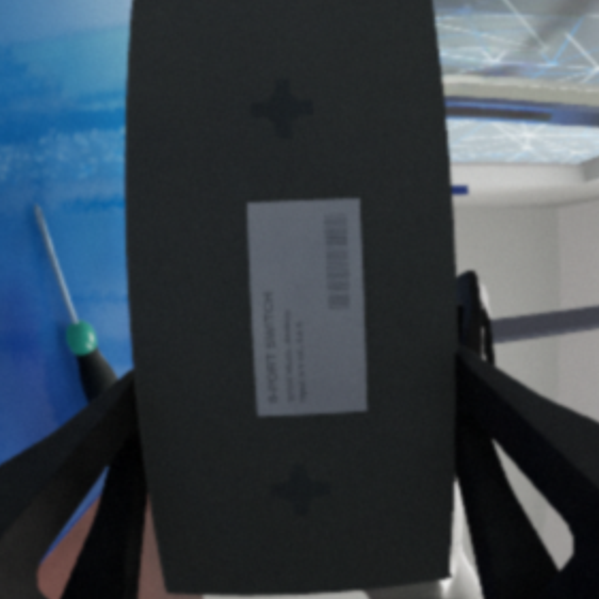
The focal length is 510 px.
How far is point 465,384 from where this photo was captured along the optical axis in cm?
9.8

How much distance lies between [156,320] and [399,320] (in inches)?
1.99

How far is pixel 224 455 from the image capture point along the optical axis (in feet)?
0.349

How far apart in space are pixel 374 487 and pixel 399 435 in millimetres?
13

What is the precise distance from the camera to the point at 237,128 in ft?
0.328

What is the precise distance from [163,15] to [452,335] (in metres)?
0.095

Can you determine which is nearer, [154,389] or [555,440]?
[555,440]

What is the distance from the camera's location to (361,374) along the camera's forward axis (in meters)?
0.105

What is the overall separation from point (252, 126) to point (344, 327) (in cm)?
4.5

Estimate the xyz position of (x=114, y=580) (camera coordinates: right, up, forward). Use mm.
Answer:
(-37, -58, 89)

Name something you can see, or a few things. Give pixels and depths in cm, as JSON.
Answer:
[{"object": "electronic component", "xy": [271, 408], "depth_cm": 10.5}, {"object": "green handled screwdriver", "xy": [96, 376], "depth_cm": 28.3}]

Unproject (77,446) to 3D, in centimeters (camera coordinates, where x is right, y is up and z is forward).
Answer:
(-3.6, -2.5, 7.7)

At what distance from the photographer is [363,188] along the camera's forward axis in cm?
10.2

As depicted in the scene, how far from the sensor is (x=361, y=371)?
0.344 feet

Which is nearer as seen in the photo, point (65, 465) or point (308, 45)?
point (65, 465)

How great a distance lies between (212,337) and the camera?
10.4 cm

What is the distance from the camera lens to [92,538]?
94 millimetres
